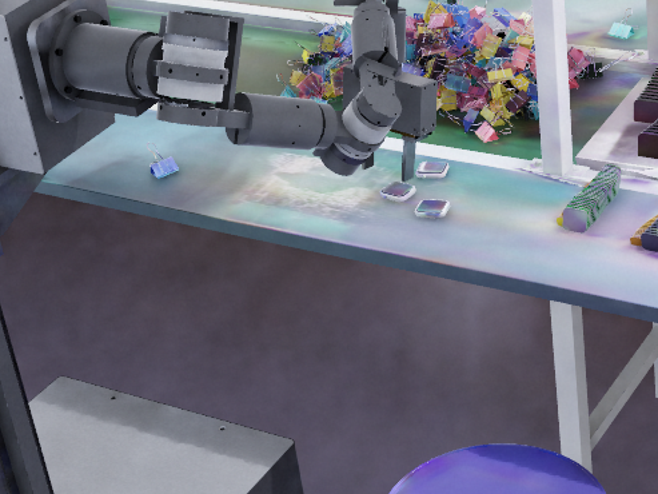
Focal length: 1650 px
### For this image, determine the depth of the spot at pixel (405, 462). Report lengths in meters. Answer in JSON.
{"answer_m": 3.29}

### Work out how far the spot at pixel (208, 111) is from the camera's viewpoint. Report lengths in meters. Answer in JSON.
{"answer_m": 2.22}

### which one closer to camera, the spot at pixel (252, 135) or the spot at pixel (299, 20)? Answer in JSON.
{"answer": "spot at pixel (252, 135)"}

